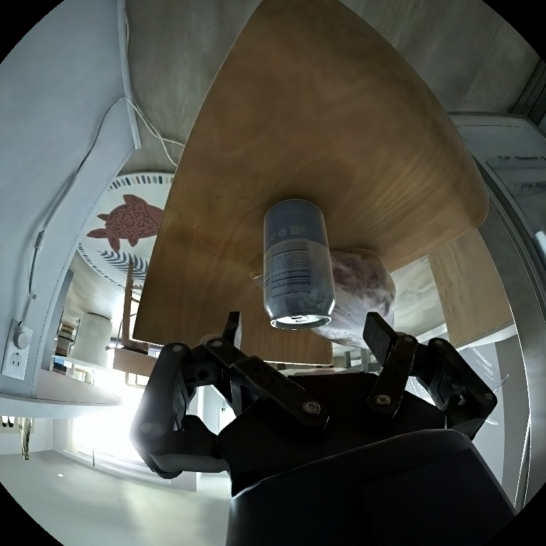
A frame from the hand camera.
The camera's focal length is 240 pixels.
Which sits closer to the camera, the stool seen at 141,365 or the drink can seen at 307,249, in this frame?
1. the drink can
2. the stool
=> 1
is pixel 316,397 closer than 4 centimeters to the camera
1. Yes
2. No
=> 2
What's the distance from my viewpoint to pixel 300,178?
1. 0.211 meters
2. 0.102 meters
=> 1
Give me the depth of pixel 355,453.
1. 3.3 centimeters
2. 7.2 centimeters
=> 1
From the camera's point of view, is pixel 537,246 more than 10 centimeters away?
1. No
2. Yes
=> 2
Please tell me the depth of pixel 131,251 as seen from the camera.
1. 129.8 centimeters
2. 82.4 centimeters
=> 1
